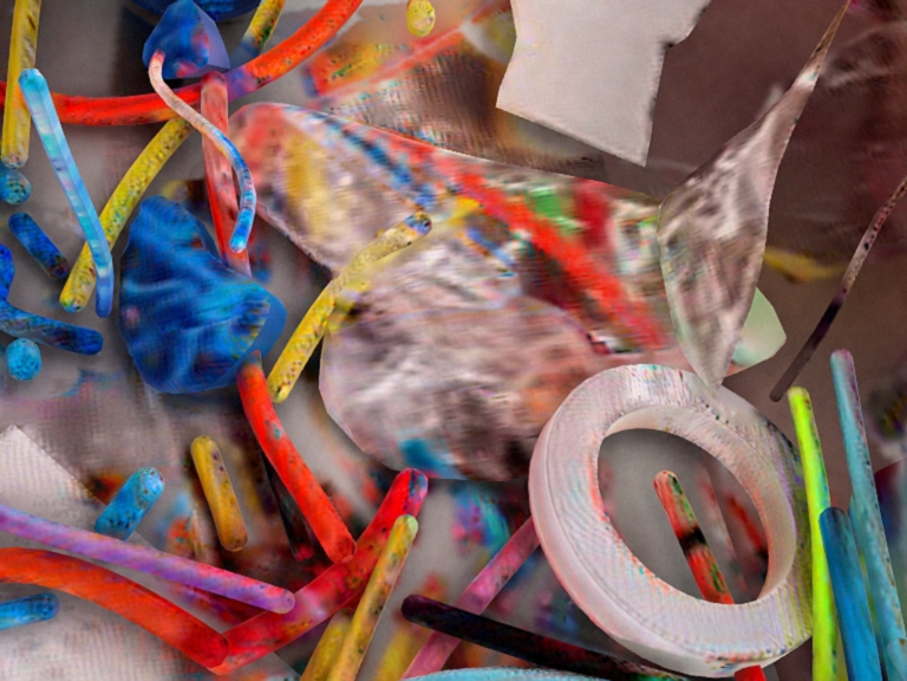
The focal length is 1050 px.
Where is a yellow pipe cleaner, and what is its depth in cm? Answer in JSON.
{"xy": [366, 614], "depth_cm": 22.4}
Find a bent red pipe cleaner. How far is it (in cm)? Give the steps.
Pixel: (408, 486)
Opposite edges: (220, 674), (427, 489)
Size in pixels = √((427 − 220)² + (674 − 489)²) = 278 px
Physical size ≈ 6.1 cm
Depth = focal length × physical size ÷ size in pixels = 1050 × 6.1 ÷ 278 = 23.0 cm
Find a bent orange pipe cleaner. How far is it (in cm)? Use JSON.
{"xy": [87, 582], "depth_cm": 21.9}
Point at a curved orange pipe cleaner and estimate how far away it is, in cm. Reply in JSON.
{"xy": [299, 51], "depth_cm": 28.2}
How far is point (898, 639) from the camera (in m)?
0.232
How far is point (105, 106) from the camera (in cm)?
27.4
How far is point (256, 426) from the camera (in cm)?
24.4
